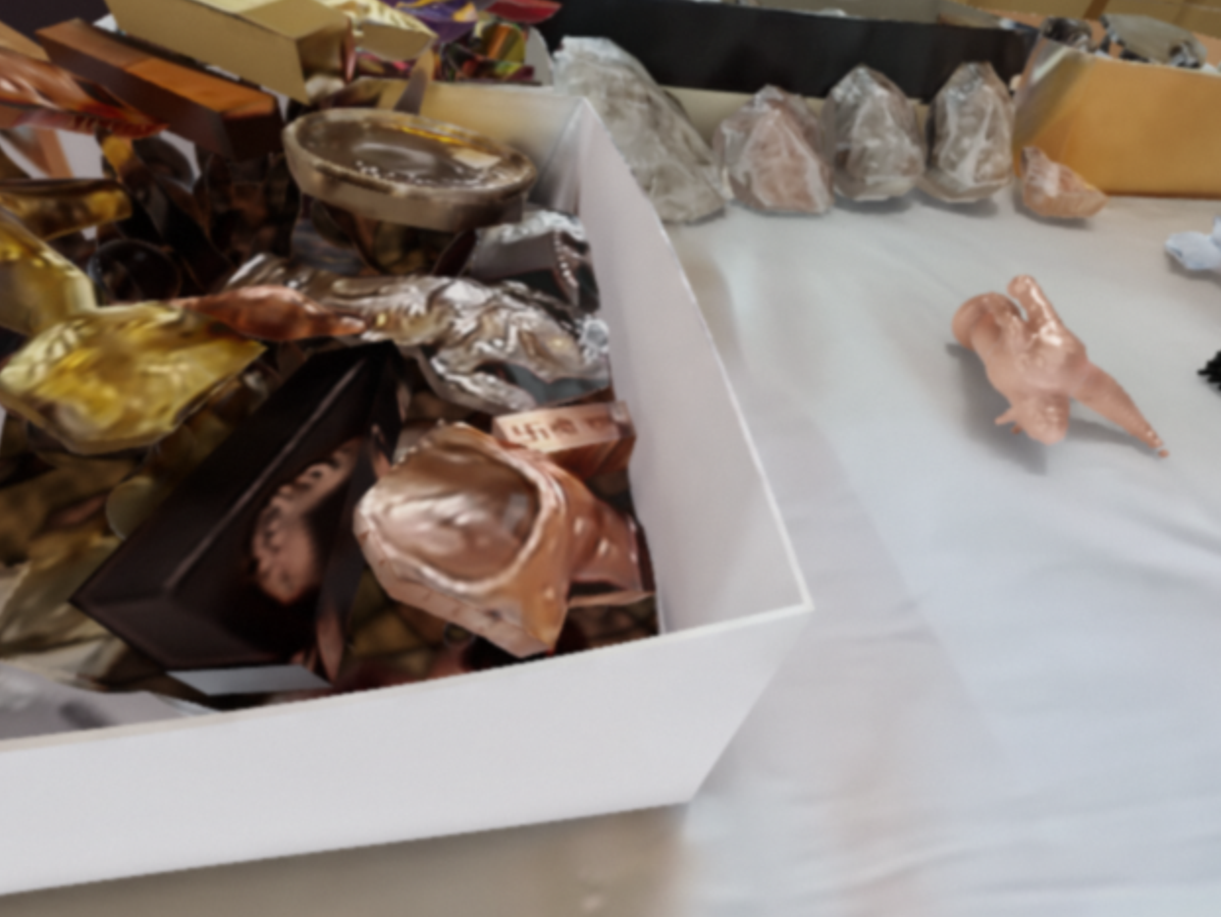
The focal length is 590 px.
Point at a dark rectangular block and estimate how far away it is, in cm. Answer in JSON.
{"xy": [279, 533], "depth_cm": 14.4}
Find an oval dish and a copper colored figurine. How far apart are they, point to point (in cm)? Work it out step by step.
Oval dish: at (403, 152), depth: about 23.2 cm
Copper colored figurine: at (1035, 389), depth: about 26.4 cm
Offset across the image: about 28.9 cm
Depth offset = 26.4 - 23.2 = 3.2 cm
Distance = sqrt(offset across the image^2 + depth offset^2) = sqrt(28.9^2 + 3.2^2) = 29.1 cm
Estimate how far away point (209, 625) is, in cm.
13.0
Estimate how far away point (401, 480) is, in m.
0.149
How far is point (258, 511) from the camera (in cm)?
14.8
